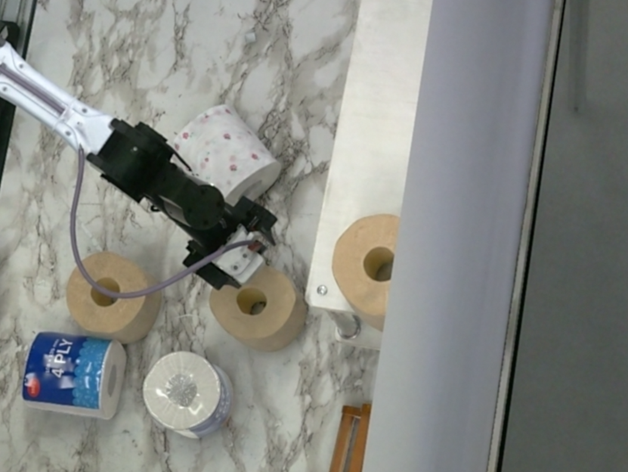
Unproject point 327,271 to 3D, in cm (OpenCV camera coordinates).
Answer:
(1.6, 4.3, 217.6)

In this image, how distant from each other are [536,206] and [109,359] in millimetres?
643

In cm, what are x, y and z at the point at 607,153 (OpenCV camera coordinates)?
(53.2, -15.0, 331.2)

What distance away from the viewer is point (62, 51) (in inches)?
104.64

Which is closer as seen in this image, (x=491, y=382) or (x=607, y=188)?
(x=491, y=382)

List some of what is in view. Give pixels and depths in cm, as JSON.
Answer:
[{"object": "blue paper towel roll", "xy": [95, 382], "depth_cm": 244.1}]

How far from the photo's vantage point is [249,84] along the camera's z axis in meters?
2.608

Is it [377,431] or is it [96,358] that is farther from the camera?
[96,358]

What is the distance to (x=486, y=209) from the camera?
190.9 centimetres

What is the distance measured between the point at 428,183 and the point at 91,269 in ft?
3.736

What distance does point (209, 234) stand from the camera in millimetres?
2297

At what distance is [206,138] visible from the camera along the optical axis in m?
2.491

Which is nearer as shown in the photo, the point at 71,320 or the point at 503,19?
the point at 503,19

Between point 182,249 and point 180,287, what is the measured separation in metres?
0.055

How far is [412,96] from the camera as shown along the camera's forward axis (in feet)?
7.243

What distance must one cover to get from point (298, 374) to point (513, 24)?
72.9 centimetres

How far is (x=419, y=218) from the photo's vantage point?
138.1 centimetres

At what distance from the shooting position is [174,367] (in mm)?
2432
